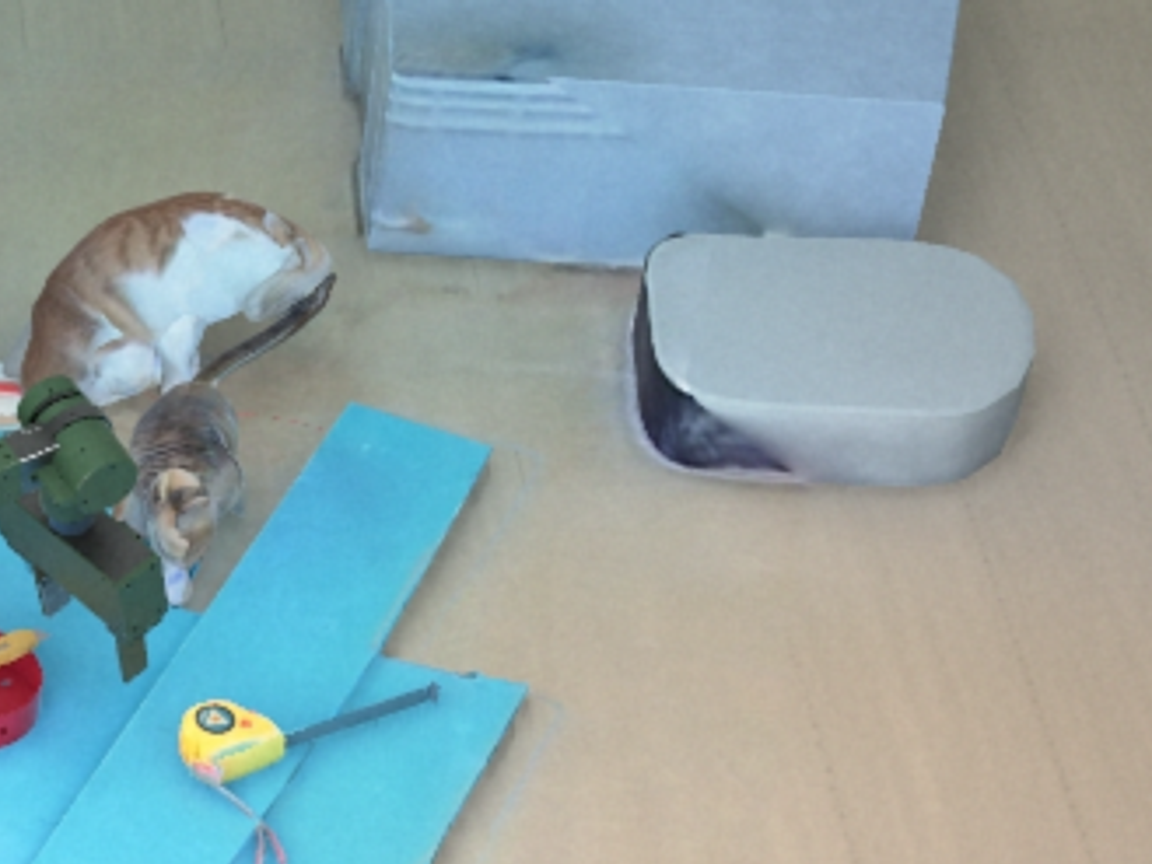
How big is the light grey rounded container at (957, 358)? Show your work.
Actual size ~ 35.6 cm
Edges: (633, 354), (1029, 367)
Size in pixels = sqrt((1029 - 633)**2 + (367 - 354)**2) = 396 px
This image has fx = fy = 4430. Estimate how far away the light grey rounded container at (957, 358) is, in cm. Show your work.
Depth = focal length * actual size / size in pixels = 4430 * 35.6 / 396 = 398.3 cm
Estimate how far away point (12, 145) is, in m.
4.211
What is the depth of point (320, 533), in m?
3.755
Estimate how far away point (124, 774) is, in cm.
348.5
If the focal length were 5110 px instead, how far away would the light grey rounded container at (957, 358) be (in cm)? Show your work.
Depth = focal length * actual size / size in pixels = 5110 * 35.6 / 396 = 459.4 cm
